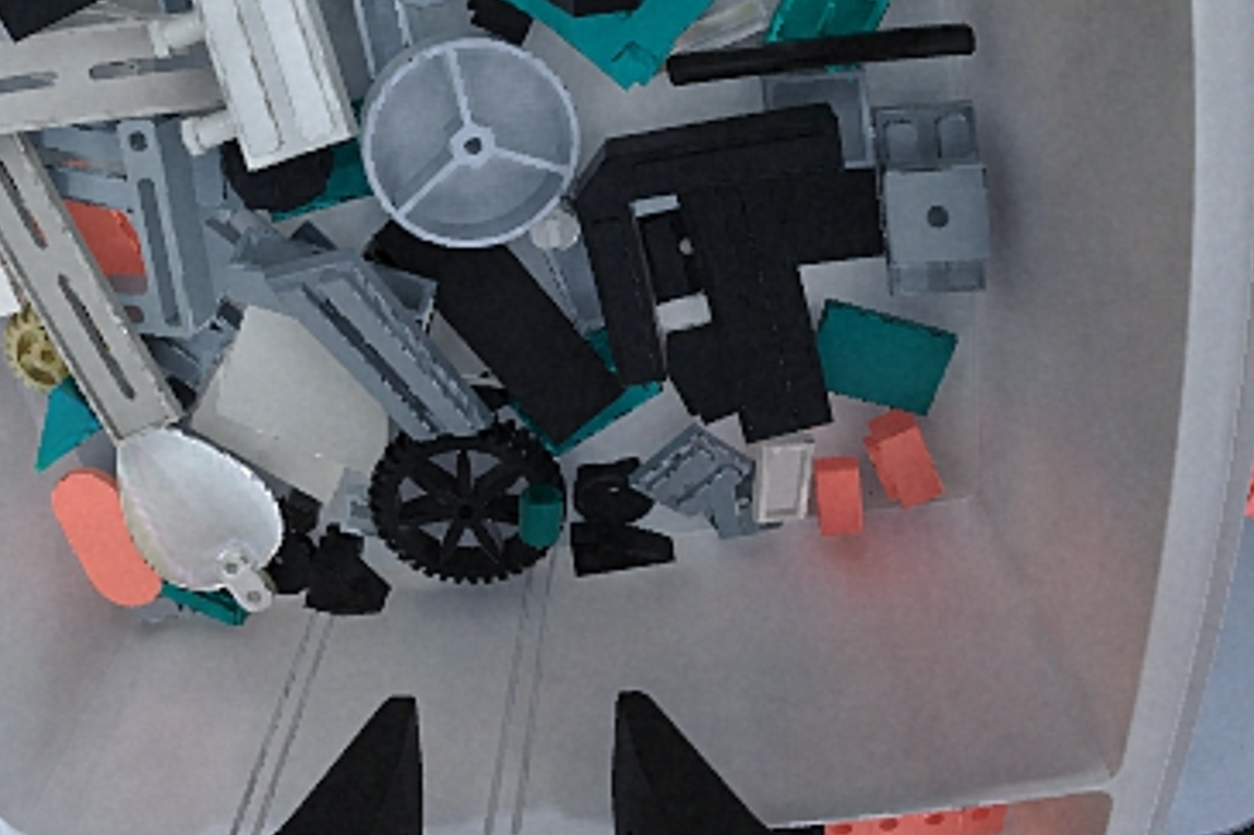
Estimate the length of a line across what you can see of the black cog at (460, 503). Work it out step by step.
True span ≈ 3.8 cm
Edge pixels: (371, 520), (566, 485)
Span in the image = √((566 − 371)² + (520 − 485)²) = 198 px
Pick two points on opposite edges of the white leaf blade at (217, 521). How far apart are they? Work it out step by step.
True span ≈ 3.5 cm
Edge pixels: (117, 486), (280, 543)
Span in the image = √((280 − 117)² + (543 − 486)²) = 173 px
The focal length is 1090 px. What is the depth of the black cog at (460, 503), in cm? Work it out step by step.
Distance = focal length × true span / span in the image = 1090 × 3.8 / 198 = 20.9 cm
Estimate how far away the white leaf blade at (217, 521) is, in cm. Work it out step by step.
Distance = focal length × true span / span in the image = 1090 × 3.5 / 173 = 22.1 cm
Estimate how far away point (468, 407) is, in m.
0.18
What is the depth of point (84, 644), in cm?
21.8
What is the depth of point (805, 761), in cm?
16.1
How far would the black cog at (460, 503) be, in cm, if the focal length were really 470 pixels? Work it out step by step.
Distance = focal length × true span / span in the image = 470 × 3.8 / 198 = 9.0 cm
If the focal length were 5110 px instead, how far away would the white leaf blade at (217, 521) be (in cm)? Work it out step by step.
Distance = focal length × true span / span in the image = 5110 × 3.5 / 173 = 103.4 cm
